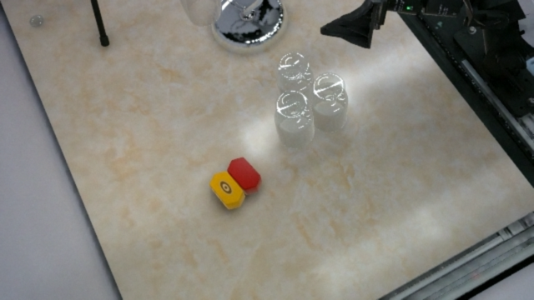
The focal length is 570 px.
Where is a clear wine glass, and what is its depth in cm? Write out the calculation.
Pixel: (289, 132)
Edge pixels: (274, 120), (313, 118)
Size in pixels = √((313 − 274)² + (120 − 118)²) = 39 px
Actual size ≈ 6.7 cm
Distance from the camera = focal length × actual size / size in pixels = 570 × 6.7 / 39 = 97.9 cm
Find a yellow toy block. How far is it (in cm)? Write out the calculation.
Pixel: (227, 196)
Edge pixels: (214, 174), (240, 205)
Size in pixels = √((240 − 214)² + (205 − 174)²) = 40 px
Actual size ≈ 7.1 cm
Distance from the camera = focal length × actual size / size in pixels = 570 × 7.1 / 40 = 101.2 cm
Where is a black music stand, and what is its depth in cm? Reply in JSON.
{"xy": [98, 17], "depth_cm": 112.6}
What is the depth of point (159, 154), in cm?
106.1
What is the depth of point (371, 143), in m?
1.025
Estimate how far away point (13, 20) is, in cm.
121.8
